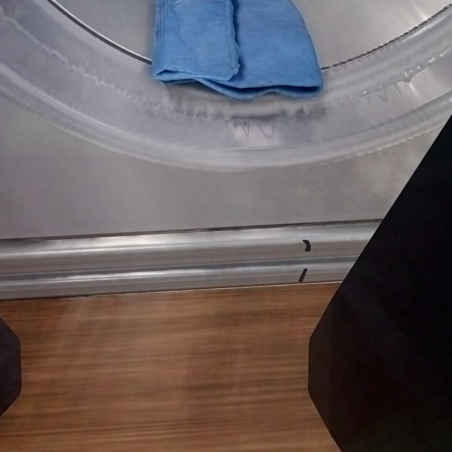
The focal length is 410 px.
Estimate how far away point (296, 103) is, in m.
0.186
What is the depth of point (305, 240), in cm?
20.1
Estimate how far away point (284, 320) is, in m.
0.212
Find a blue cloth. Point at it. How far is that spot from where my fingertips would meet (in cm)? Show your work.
Where the fingertips would meet: pixel (164, 363), depth ≈ 8.4 cm
Blue cloth: pixel (209, 15), depth ≈ 17.9 cm
Forward = object depth - fingertip depth = 17.9 - 8.4 = 9.5 cm
Right of the fingertips ≈ 1.1 cm
Down from the fingertips ≈ -11.9 cm
Distance = sqrt(forward^2 + right^2 + down^2) = sqrt(9.5^2 + 1.1^2 + (-11.9)^2) = 15.3 cm
